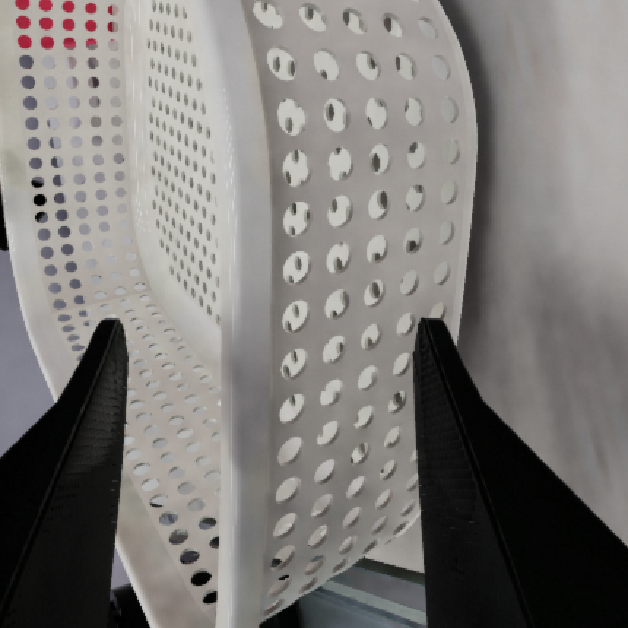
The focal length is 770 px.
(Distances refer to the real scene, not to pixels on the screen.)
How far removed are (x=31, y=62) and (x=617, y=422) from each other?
2.492ft

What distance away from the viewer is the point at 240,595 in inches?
7.36

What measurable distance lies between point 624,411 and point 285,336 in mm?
82

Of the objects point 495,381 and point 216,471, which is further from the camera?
point 216,471

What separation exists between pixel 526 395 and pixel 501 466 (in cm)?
9.7

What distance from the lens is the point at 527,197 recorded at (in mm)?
199

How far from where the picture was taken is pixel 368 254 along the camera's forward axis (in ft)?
0.859

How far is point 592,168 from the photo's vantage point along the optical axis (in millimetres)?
180

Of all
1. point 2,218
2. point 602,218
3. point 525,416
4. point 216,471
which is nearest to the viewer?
point 602,218

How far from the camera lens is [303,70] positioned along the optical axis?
16.3cm

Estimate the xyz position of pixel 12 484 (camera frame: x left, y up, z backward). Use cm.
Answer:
(4.6, -2.6, -11.6)

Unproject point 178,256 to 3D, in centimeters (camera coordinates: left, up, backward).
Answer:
(7.9, 3.4, -44.3)

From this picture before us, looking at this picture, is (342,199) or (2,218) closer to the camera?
(342,199)

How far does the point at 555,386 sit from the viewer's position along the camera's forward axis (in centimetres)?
20.4

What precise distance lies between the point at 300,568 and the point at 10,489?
0.118 m

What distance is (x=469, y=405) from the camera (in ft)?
0.440

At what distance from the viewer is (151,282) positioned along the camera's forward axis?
478 millimetres
